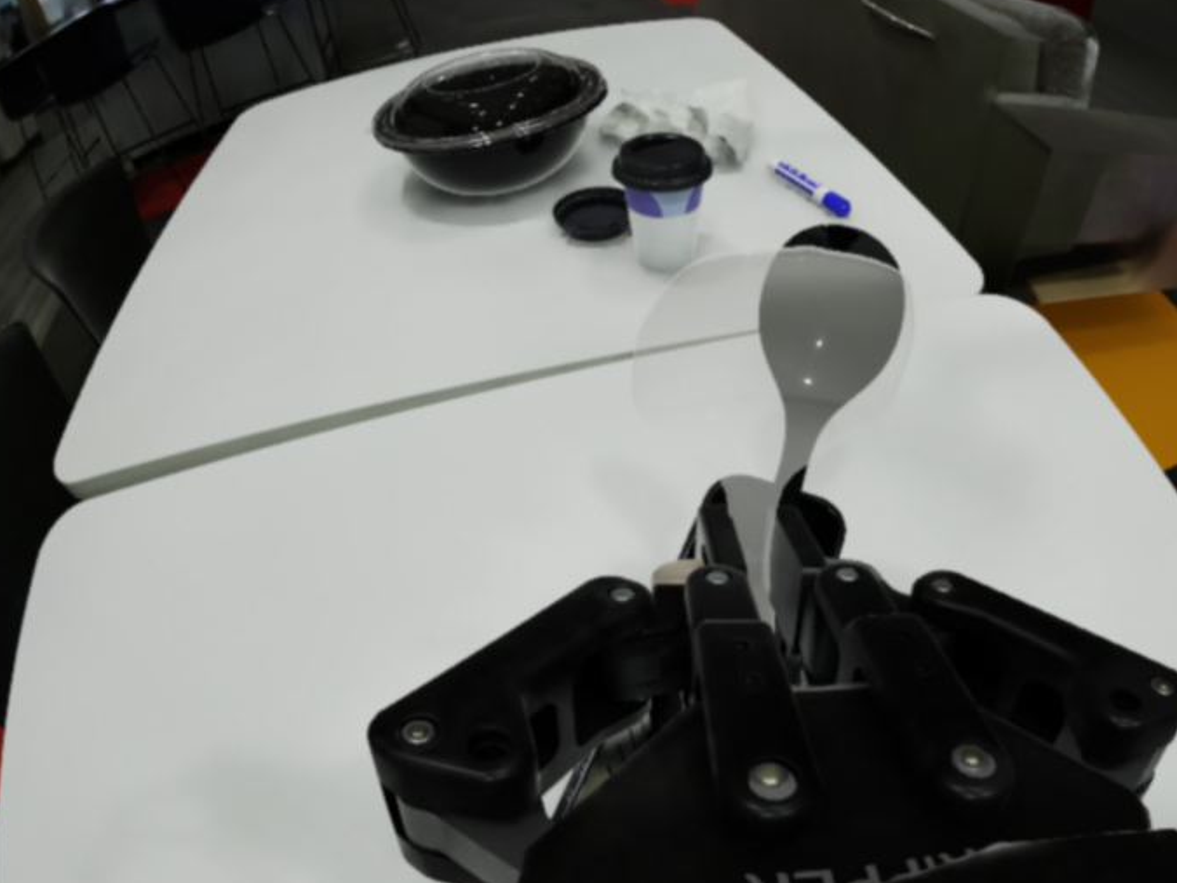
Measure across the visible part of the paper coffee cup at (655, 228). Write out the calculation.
True span: about 5.5 cm
Opposite edges: (632, 230), (697, 227)
Apparent span = sqrt((697 - 632)^2 + (230 - 227)^2) = 65 px
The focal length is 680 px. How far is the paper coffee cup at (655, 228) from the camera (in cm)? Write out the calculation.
Distance from the camera = focal length * true span / apparent span = 680 * 5.5 / 65 = 57.5 cm
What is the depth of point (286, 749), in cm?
33.2
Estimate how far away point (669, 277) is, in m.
0.569
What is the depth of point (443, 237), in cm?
63.1
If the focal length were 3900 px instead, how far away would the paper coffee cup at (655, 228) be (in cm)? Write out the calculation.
Distance from the camera = focal length * true span / apparent span = 3900 * 5.5 / 65 = 330.0 cm
